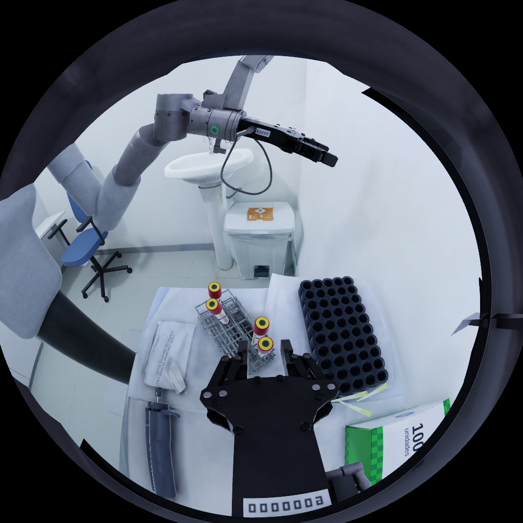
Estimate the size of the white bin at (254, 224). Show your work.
Physical span ≈ 49.6 cm
Opposite edges: (259, 202), (259, 276)
Span in the image = 276 - 202 = 74 px
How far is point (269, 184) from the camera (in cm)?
26.4
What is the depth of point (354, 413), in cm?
16.5
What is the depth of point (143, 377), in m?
0.201
